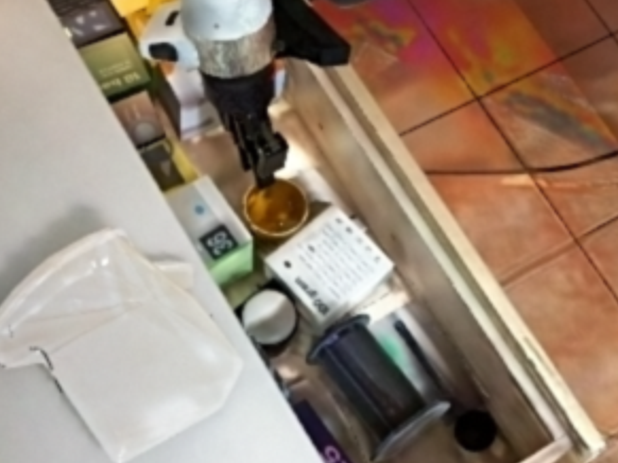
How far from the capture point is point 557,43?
2349 millimetres

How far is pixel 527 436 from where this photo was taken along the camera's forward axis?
1.186 meters

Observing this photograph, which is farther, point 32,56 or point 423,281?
point 423,281

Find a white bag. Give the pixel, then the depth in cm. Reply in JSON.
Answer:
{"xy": [130, 376], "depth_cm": 100.0}

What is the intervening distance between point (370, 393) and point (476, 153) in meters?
1.120

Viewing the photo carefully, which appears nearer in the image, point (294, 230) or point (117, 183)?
point (117, 183)

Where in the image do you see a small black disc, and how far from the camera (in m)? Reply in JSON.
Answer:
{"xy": [478, 434], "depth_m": 1.243}

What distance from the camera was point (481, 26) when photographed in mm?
2351

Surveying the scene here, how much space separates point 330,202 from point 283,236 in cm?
6.7

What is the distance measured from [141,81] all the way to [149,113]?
0.042 m

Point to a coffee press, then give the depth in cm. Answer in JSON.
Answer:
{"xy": [393, 391], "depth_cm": 118.2}

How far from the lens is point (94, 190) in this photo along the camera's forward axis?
1115mm

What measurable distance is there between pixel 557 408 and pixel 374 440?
8.53 inches

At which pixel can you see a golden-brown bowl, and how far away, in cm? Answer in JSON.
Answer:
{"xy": [266, 200], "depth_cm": 131.8}

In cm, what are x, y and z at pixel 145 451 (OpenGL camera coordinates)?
(-14.0, -19.1, -101.5)

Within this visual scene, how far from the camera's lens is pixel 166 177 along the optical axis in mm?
1273

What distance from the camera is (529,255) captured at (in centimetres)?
214.2

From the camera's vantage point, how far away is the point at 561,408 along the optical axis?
110.8cm

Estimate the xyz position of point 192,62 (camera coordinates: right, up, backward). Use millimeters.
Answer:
(-111, 163, -1127)

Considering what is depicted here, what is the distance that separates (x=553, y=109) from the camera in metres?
2.281

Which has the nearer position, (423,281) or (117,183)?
(117,183)
